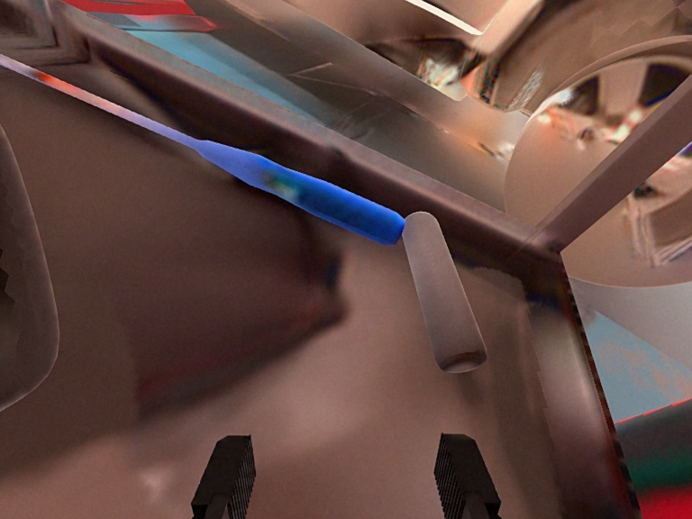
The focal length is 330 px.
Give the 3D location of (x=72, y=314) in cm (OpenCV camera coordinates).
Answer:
(-14.4, 2.9, 17.4)

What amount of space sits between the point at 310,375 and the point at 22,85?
0.33m

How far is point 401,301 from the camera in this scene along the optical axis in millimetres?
258

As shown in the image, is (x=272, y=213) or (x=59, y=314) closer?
(x=59, y=314)

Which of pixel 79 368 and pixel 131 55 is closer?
pixel 79 368

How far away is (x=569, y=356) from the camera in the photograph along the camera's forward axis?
0.776ft

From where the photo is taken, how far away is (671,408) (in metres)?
0.28

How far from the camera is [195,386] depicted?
171 millimetres

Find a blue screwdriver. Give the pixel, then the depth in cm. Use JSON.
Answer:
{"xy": [291, 185], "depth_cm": 27.1}

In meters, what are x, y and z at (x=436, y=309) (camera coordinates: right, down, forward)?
(0.062, 0.034, 0.228)

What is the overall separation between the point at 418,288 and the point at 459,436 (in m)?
0.17

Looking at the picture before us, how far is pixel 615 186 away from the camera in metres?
0.26

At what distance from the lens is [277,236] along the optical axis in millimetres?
259

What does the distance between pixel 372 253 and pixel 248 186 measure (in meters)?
0.12

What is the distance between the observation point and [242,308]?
0.21 meters

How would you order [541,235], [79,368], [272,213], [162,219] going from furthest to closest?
[541,235] → [272,213] → [162,219] → [79,368]

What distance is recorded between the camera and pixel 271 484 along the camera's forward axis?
15.5 cm

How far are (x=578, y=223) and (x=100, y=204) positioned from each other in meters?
0.37

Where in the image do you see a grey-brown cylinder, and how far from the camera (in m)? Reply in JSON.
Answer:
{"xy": [457, 317], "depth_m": 0.219}
